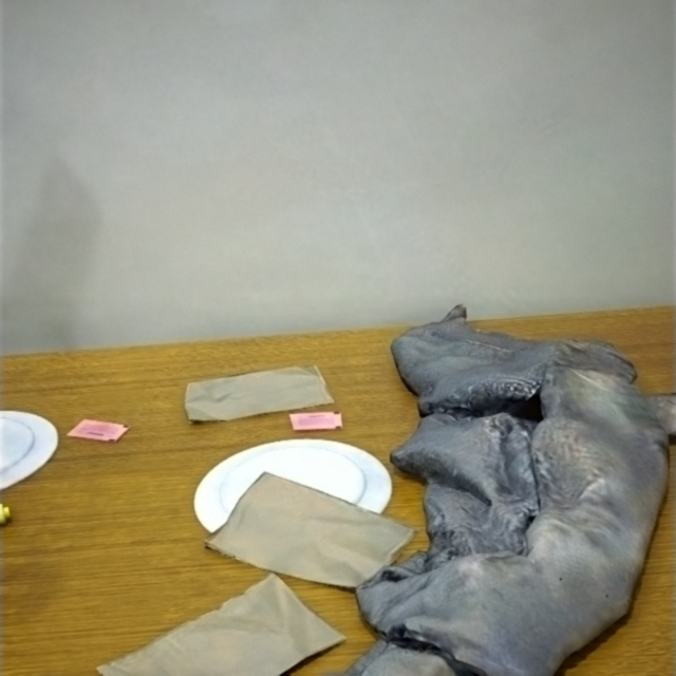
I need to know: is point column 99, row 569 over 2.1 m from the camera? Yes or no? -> no
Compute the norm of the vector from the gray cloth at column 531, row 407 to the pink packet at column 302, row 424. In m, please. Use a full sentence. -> The vector from the gray cloth at column 531, row 407 to the pink packet at column 302, row 424 has a length of 0.242 m.
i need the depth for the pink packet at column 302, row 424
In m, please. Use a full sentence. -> The pink packet at column 302, row 424 is at a depth of 1.079 m.
